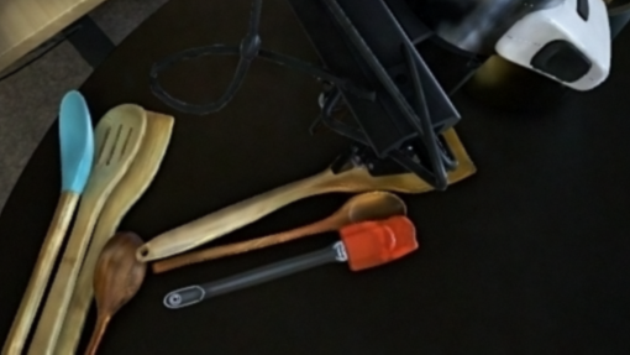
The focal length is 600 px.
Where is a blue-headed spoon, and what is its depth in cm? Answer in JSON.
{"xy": [75, 146], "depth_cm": 58.6}
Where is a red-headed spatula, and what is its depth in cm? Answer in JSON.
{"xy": [363, 238], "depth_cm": 51.4}
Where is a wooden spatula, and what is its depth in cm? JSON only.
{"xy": [153, 132], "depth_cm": 59.4}
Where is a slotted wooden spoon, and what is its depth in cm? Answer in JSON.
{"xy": [113, 144], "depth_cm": 58.8}
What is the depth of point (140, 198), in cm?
57.1
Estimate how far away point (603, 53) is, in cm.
33.0
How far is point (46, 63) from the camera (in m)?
1.595
